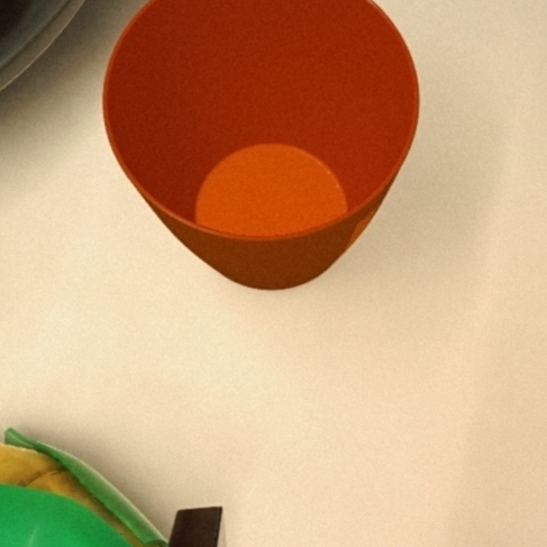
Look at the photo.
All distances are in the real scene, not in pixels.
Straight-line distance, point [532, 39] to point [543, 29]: 0.5 cm.
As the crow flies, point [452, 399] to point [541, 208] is 7.0 cm.
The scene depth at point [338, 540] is 29.6 cm.
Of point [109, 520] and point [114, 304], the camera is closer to point [109, 520].
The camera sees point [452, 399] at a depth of 30.8 cm.
